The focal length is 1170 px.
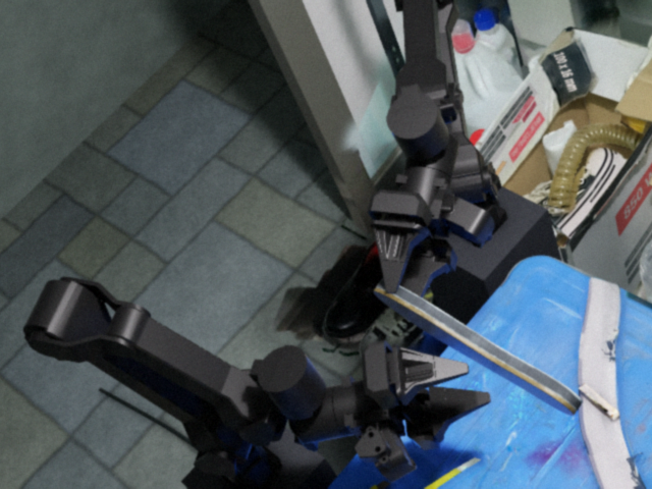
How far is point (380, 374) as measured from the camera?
3.868 feet

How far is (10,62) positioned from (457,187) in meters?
1.416

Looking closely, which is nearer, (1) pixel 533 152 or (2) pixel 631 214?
(2) pixel 631 214

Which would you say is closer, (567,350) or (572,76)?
(567,350)

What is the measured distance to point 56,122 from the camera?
8.941 ft

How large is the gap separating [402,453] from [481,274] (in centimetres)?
42.5

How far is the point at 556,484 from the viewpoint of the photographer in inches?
53.42

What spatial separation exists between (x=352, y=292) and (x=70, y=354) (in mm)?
1041

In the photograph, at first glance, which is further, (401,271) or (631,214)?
(631,214)

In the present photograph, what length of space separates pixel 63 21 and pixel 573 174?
1.239 meters

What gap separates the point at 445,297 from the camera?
5.669 feet

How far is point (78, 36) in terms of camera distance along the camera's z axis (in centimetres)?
267.1

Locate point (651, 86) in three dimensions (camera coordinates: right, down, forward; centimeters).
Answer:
(53.3, -25.9, 190.6)

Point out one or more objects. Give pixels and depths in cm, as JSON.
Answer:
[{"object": "long curved whitish-pink strip", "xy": [592, 364], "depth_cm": 141.9}, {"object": "small pale block", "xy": [588, 393], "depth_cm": 138.5}]

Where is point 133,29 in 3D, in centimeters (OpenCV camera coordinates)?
(-45.7, -51.2, 277.3)

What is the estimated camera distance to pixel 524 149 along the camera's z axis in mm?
2049

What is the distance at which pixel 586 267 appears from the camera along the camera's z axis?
1.861 metres

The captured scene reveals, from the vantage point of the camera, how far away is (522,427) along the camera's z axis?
1.415m
